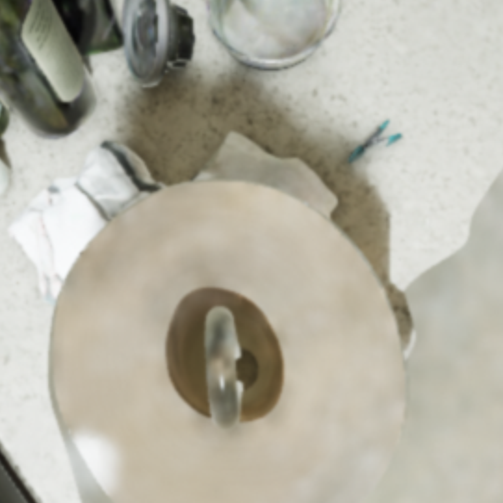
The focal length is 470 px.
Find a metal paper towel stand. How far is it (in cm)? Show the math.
Position in the image: (216, 331)
Edge pixels: (220, 306), (227, 430)
Apparent span = sqrt((227 - 220)^2 + (430 - 306)^2) = 124 px
Actual span: about 3.8 cm
Distance = focal length * actual span / apparent span = 470 * 3.8 / 124 = 14.4 cm
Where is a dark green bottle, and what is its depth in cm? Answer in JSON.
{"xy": [10, 10], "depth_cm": 32.1}
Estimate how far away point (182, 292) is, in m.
0.162
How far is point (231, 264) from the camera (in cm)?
16.2
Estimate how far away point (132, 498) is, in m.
0.156
